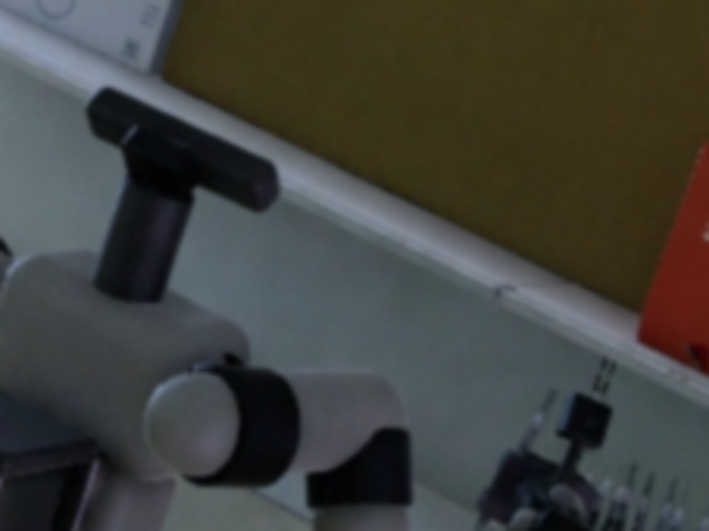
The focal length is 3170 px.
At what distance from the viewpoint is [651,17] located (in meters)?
3.048

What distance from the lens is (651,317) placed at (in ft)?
9.634

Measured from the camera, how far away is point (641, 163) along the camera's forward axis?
3056 mm

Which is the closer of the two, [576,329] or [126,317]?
[126,317]

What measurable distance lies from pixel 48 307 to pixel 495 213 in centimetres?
72.1

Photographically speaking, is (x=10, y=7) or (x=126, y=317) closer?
(x=126, y=317)

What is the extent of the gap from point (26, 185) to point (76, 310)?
3.688 ft

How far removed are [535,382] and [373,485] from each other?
2.519 feet

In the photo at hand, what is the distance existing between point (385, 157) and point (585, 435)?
0.448 metres

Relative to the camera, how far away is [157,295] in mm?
2545

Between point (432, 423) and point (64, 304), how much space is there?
0.884 m

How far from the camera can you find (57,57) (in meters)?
3.329

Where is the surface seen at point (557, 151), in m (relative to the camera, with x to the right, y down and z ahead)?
(0.199, -0.112, 3.110)

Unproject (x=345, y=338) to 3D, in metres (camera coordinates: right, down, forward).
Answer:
(-0.010, 0.079, 3.414)

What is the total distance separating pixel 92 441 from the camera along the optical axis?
8.208ft

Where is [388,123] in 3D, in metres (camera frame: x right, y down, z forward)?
(0.035, -0.144, 3.223)

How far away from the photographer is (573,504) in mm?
2835

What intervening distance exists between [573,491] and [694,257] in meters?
0.251

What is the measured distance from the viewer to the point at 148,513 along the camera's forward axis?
2.560m

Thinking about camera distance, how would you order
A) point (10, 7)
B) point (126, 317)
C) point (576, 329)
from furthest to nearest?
1. point (10, 7)
2. point (576, 329)
3. point (126, 317)

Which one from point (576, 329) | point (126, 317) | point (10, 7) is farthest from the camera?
point (10, 7)

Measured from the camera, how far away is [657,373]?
289.7 centimetres
